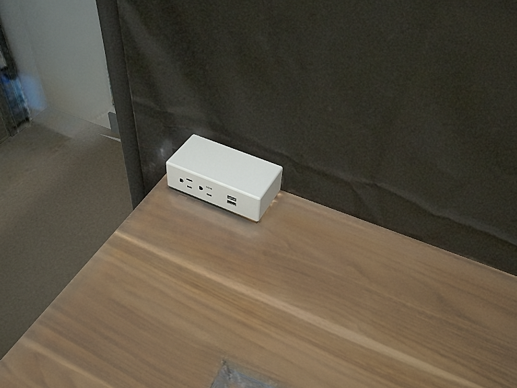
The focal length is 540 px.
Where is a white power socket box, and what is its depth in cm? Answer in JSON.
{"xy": [196, 164], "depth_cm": 72.1}
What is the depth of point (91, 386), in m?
0.56
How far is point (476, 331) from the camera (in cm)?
62.1
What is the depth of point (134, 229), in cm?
70.1
